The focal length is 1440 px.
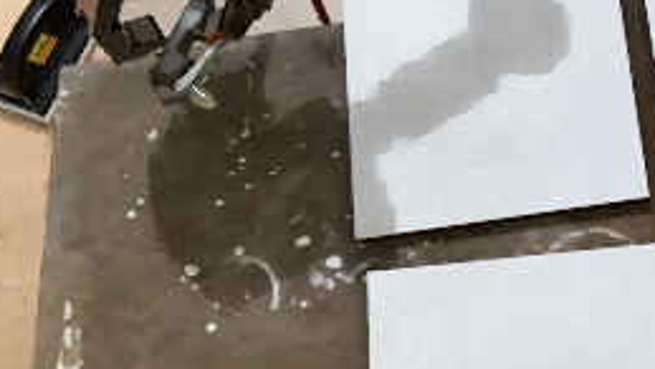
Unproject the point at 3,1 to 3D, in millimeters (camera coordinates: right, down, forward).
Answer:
(-406, -230, 1812)

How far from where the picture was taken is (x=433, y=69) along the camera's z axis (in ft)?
4.29

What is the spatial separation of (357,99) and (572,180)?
0.22 meters

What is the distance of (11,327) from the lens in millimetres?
1594

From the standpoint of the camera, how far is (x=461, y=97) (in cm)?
128.8

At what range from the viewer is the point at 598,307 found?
3.829 feet

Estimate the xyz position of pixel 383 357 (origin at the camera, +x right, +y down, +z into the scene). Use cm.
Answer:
(4.6, 14.5, 119.5)

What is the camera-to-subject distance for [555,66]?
1.28 meters

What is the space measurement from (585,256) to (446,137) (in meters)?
0.17

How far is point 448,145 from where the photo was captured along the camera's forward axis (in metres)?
1.27

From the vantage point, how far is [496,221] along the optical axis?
1.23m

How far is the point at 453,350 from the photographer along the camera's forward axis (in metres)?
1.18

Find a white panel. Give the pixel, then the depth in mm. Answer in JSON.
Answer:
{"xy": [527, 132], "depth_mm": 1256}
